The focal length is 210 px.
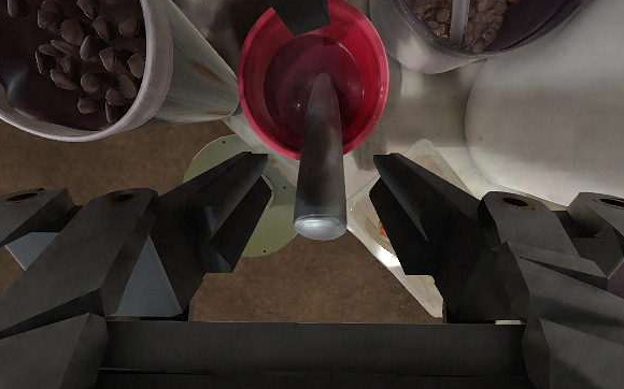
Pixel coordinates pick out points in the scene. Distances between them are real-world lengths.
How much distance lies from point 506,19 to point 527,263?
0.272 meters

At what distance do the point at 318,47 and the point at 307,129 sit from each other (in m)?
0.077

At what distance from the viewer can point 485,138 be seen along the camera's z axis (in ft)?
0.638

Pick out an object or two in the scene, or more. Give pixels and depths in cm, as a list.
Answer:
- ice cream scoop (318, 162): 12.0 cm

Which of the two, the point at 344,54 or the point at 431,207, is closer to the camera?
the point at 431,207

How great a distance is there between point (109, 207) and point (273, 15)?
150 millimetres

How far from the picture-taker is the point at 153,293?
4.7 cm

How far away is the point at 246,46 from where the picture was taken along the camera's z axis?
0.143 m

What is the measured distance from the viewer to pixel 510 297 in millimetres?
24

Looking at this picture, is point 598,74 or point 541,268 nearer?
point 541,268

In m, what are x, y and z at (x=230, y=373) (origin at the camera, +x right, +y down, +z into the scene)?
(-0.008, 0.019, 0.022)

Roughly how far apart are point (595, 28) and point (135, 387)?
9.17 inches

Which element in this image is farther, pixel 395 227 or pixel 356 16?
pixel 356 16

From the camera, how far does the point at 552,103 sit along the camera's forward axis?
0.133m

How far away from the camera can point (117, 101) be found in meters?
0.099

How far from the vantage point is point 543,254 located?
2.6 cm

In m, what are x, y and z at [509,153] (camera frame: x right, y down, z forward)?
(0.169, -0.035, 0.173)

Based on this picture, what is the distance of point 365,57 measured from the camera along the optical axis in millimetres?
153
